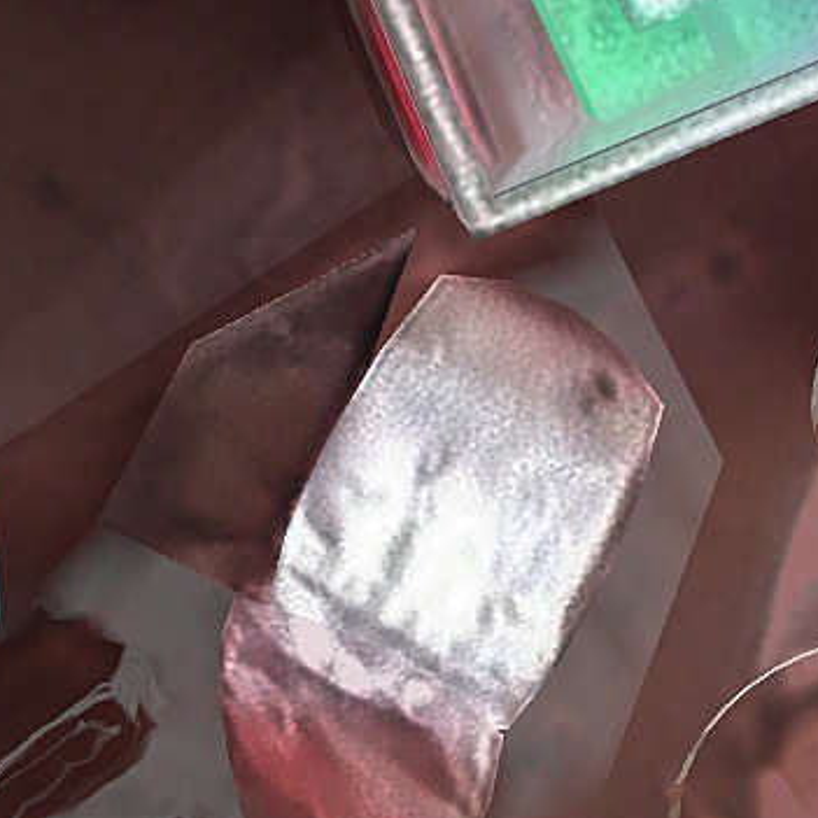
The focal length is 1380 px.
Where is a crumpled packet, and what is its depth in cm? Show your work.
Location: (485, 546)
Edge pixels: (293, 516), (563, 653)
Apparent size = sqrt((563 - 293)^2 + (653 - 516)^2) = 303 px
Actual size: about 9.0 cm
Depth = focal length * actual size / apparent size = 1380 * 9.0 / 303 = 41.0 cm
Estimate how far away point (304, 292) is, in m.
0.363
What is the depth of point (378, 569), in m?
0.382
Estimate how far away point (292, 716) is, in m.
0.390
